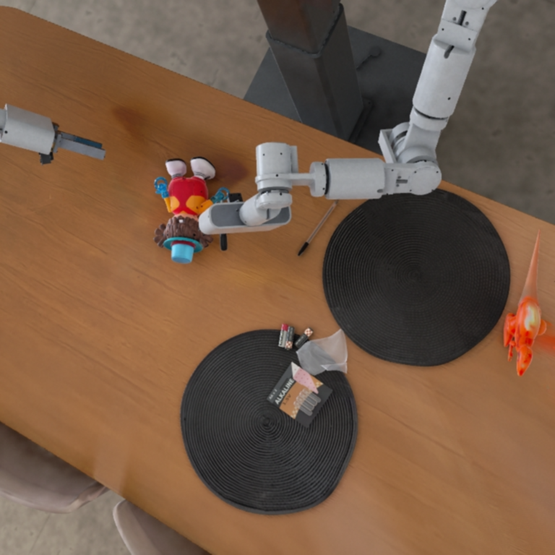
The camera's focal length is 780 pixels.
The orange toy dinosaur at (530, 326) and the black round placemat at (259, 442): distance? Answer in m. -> 0.61 meters
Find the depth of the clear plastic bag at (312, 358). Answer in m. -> 1.67 meters
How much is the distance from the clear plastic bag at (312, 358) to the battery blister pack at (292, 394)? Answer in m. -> 0.09 meters
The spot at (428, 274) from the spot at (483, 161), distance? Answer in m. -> 0.96 meters
